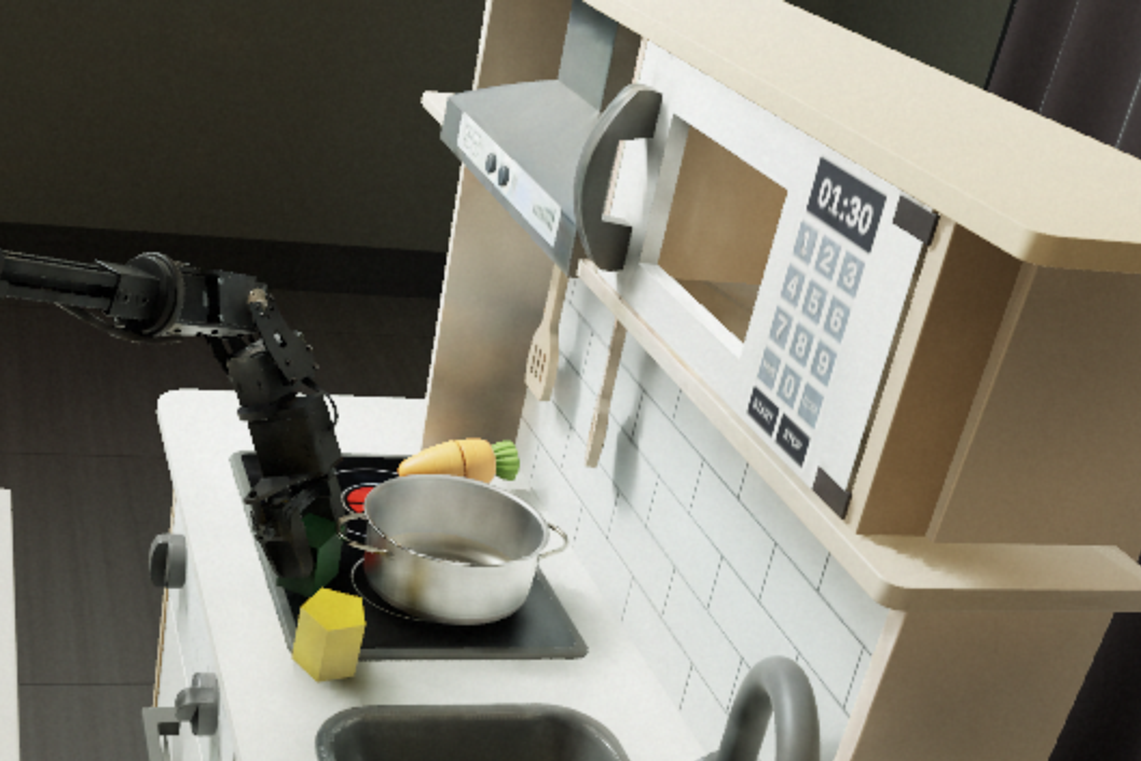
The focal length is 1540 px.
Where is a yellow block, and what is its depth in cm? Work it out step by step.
Position in the image: (335, 613)
Endpoints: (320, 681), (337, 593)
Span in pixels = √((337 − 320)² + (681 − 593)²) = 90 px
Physical span ≈ 5.2 cm
Distance from the camera = focal length × physical span / span in pixels = 1540 × 5.2 / 90 = 89.0 cm
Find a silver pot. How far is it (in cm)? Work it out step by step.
Position in the image: (421, 563)
Endpoints: (376, 487), (521, 603)
Span in pixels = √((521 − 376)² + (603 − 487)²) = 186 px
Physical span ≈ 12.4 cm
Distance from the camera = focal length × physical span / span in pixels = 1540 × 12.4 / 186 = 102.7 cm
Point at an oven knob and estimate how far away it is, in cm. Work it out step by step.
Position in the image: (199, 701)
Endpoints: (197, 672), (197, 736)
Span in pixels = 736 − 672 = 64 px
Physical span ≈ 4.0 cm
Distance from the camera = focal length × physical span / span in pixels = 1540 × 4.0 / 64 = 96.2 cm
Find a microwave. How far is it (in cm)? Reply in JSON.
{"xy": [809, 300], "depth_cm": 61.1}
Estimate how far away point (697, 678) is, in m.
0.915
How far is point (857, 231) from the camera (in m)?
0.580
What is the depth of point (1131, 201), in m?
0.539
